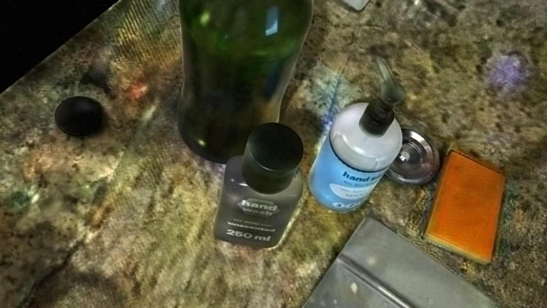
The small black dome measures 1.9 inches across.
From the image, the width of the orange sponge is estimated at 2.9 inches.
For the small black dome versus the soap pump bottle at pixel <345, 157>, closer to the camera is the soap pump bottle.
